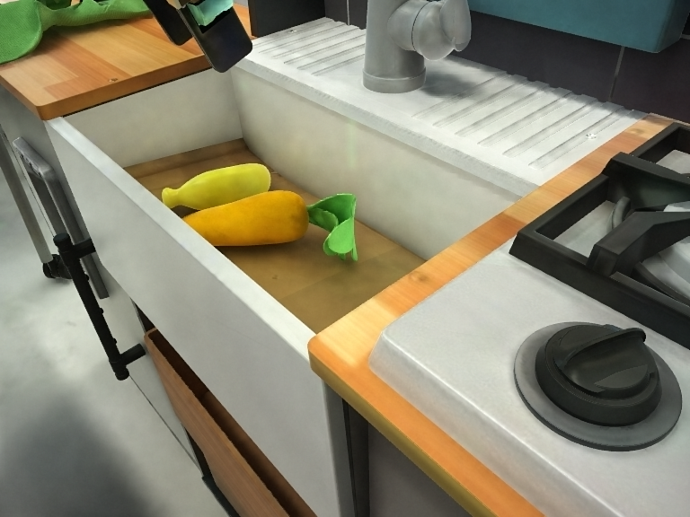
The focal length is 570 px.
real distance the point at (x=602, y=241) to the toy carrot @ (x=265, y=214) ... 23.6 cm
additional distance the toy carrot @ (x=265, y=214) beyond the stove knob @ (x=574, y=362) ... 21.9 cm
the point at (x=602, y=241) depth ... 20.7 cm
the grey wheeled furniture @ (x=48, y=258) z distance from camera ... 110.8 cm
the tap lever @ (x=437, y=21) camera distance ... 35.6 cm
